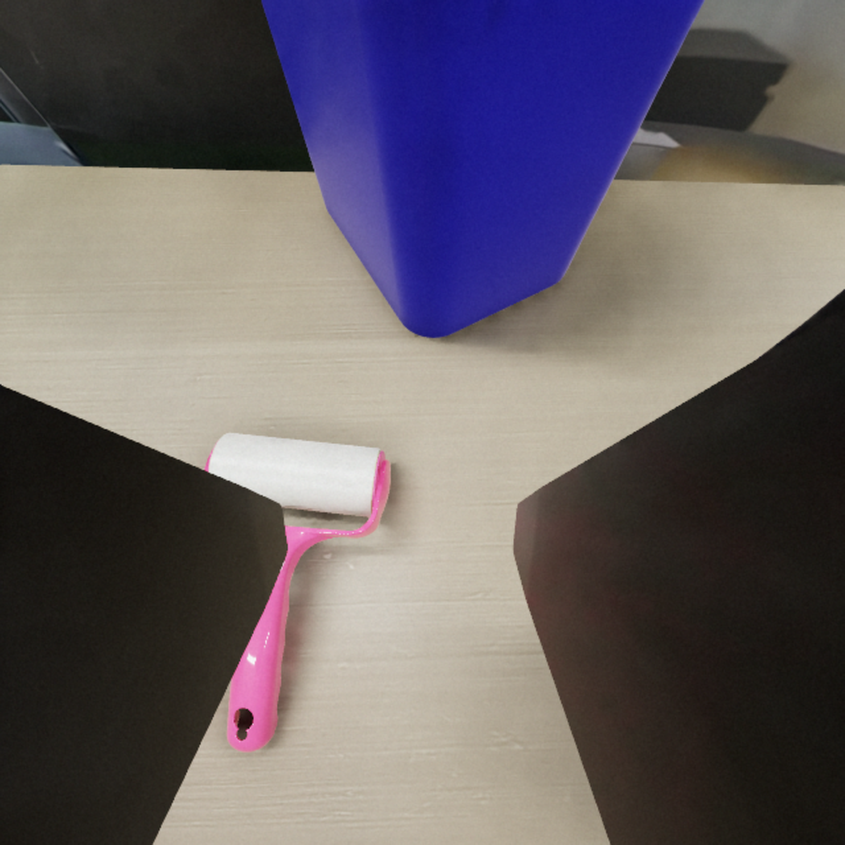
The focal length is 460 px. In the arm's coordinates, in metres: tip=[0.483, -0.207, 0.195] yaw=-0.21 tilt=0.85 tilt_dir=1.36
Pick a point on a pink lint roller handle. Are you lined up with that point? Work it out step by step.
Pink lint roller handle: at (262, 666)
Going straight down, the gripper lands at: (416, 596)
Gap right in the image ≈ -0.078 m
Gap up in the image ≈ -0.036 m
Image right, in the arm's axes = (cos(yaw), sin(yaw)) = (cos(-0.21), sin(-0.21)) = (0.978, -0.208)
Image up, in the arm's axes = (-sin(yaw), cos(yaw)) = (0.208, 0.978)
Move = gap right × image right + gap up × image up = -0.078 × (0.978, -0.208) + (-0.036) × (0.208, 0.978) = (-0.084, -0.019) m
Goal = tip + move = (0.483, -0.207) + (-0.084, -0.019) = (0.399, -0.226) m
Length of the move = √((-0.084)² + (-0.019)²) = 0.086 m
Lined up (within 0.02 m)? 0.086 ≥ 0.02, so no
